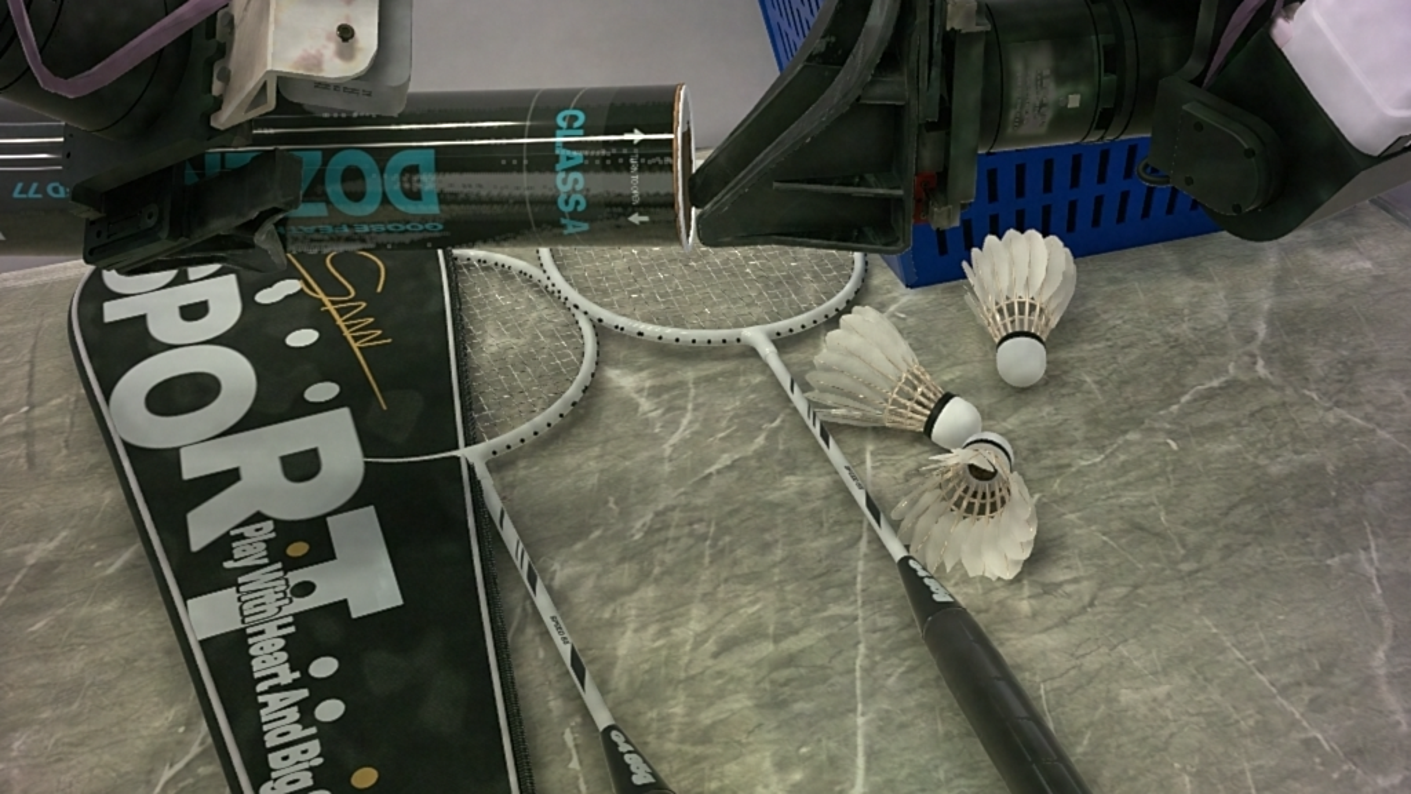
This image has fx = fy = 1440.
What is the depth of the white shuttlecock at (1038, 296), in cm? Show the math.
Actual size ≈ 6.1 cm
Edges: (979, 324), (1075, 279)
Apparent size = sqrt((1075 - 979)^2 + (324 - 279)^2) = 106 px
Depth = focal length * actual size / apparent size = 1440 * 6.1 / 106 = 82.9 cm
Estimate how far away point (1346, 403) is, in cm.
75.7
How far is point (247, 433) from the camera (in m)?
0.772
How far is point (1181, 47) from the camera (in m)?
0.526
